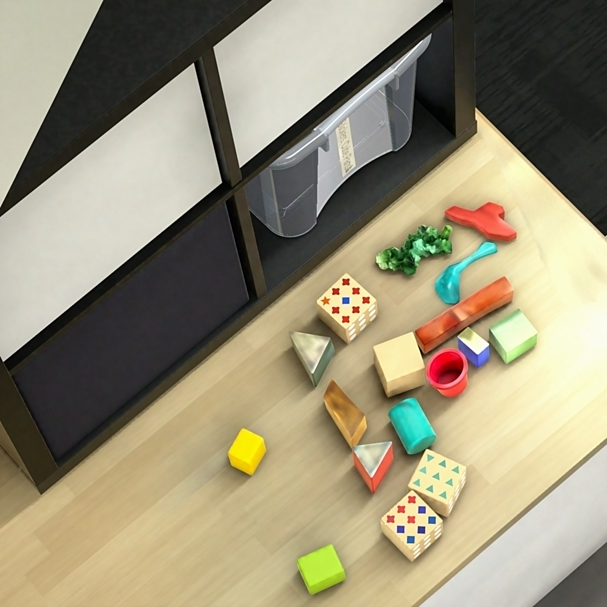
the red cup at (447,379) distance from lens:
3.17 m
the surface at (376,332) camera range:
3.21 m
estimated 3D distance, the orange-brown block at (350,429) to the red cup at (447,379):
0.16 m
